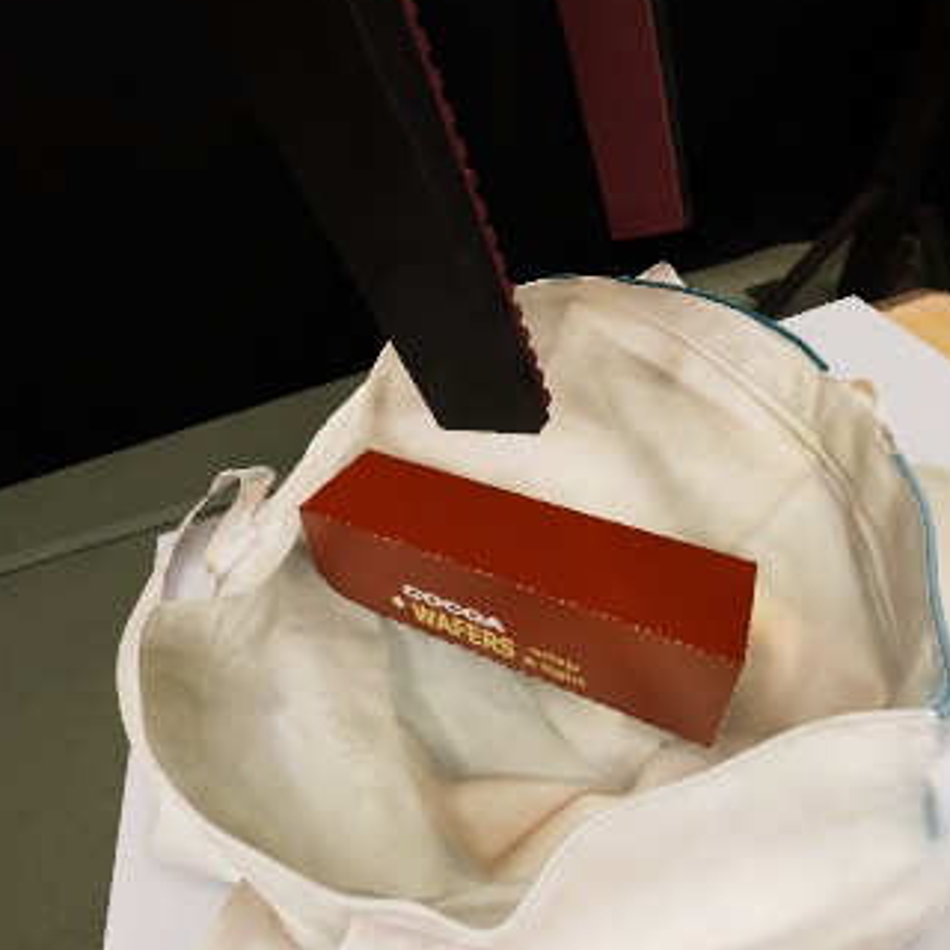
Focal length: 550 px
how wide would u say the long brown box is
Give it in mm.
About 69 millimetres.
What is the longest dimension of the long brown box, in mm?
About 178 millimetres.
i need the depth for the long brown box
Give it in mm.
About 180 millimetres.
